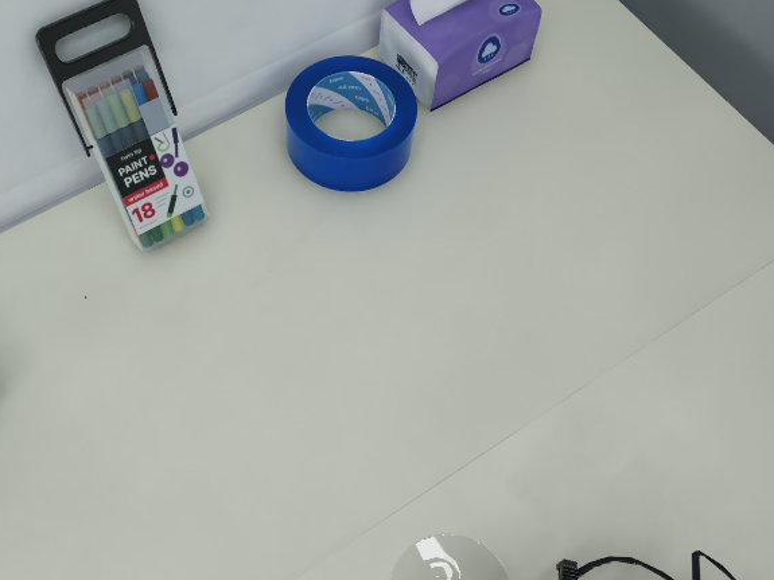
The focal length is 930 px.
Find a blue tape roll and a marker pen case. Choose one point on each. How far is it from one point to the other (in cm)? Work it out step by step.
Blue tape roll: pixel (352, 156), depth: about 80.7 cm
Marker pen case: pixel (154, 141), depth: about 74.9 cm
Difference in the image plane: about 16.1 cm
Depth difference = 80.7 - 74.9 = 5.8 cm
Straight-line distance = sqrt(difference in the image plane^2 + depth difference^2) = sqrt(16.1^2 + 5.8^2) = 17.1 cm
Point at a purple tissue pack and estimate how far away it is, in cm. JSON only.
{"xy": [450, 2], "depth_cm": 85.0}
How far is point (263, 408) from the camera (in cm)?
75.7
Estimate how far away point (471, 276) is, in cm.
81.6
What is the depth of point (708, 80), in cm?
101.7
